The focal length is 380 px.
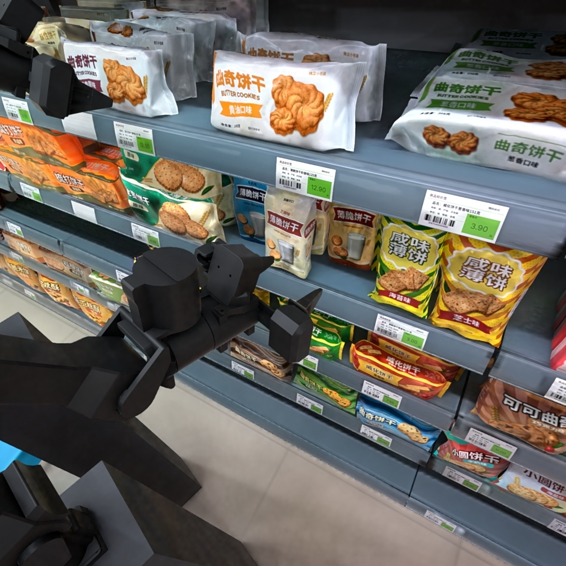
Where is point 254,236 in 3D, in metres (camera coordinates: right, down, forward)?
(-0.054, -0.090, 0.732)

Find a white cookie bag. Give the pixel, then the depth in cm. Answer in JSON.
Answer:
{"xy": [267, 93], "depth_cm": 44.4}

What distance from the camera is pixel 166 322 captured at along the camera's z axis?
0.347 metres

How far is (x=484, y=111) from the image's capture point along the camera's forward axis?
371mm

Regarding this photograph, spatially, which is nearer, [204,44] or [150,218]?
[204,44]

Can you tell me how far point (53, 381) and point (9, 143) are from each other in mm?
833

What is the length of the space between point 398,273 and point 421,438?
550 mm

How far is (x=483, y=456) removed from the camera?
0.818 metres

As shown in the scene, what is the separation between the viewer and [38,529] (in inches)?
12.95

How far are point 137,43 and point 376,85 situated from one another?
0.376 meters

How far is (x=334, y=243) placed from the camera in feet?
2.119

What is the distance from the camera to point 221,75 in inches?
18.38

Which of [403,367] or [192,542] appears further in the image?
[403,367]

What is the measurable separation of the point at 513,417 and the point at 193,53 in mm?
782

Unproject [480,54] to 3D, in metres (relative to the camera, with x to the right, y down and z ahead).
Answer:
(0.237, -0.274, 0.454)

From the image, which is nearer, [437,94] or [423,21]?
[437,94]

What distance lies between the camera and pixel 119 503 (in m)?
0.469

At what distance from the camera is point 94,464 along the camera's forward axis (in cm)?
85.5
